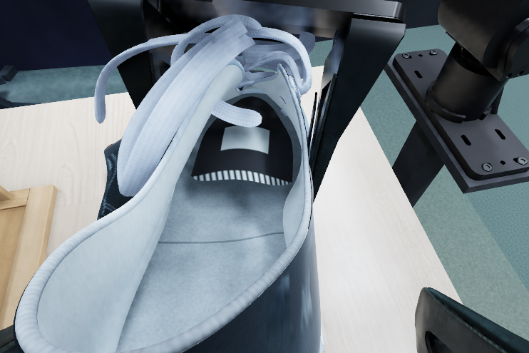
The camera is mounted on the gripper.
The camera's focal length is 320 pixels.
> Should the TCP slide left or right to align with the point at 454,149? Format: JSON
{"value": "right"}
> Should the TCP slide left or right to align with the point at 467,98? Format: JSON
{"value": "right"}
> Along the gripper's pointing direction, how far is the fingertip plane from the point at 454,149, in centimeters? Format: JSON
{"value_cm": 24.9}
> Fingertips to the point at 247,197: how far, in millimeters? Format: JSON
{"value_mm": 66}
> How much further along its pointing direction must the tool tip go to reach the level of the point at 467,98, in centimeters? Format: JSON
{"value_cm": 26.3}
